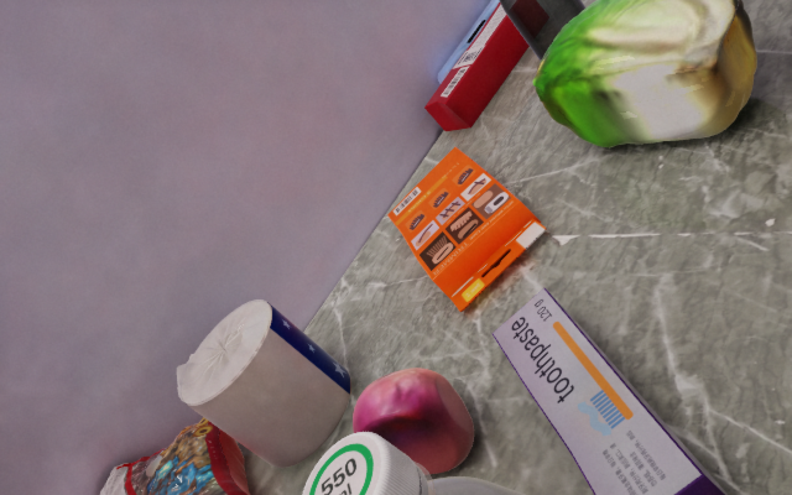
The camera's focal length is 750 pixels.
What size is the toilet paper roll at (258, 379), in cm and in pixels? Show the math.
Real size ≈ 14.0 cm
Edges: (206, 336), (327, 438)
Size in the image = √((327 - 206)² + (438 - 336)²) = 158 px
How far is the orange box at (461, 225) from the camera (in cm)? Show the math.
Real size ≈ 10.1 cm
Edges: (421, 265), (503, 185)
Size in the image = √((503 - 421)² + (265 - 185)²) = 115 px
Depth = focal length · real size / size in the image = 750 · 10.1 / 115 = 65.9 cm
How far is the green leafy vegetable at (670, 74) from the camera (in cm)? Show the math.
Real size ≈ 16.2 cm
Edges: (534, 74), (753, 74)
Size in the image = 753 - 534 = 219 px
Depth = focal length · real size / size in the image = 750 · 16.2 / 219 = 55.5 cm
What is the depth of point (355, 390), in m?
0.652
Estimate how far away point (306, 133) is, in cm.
81.2
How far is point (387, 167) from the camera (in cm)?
87.2
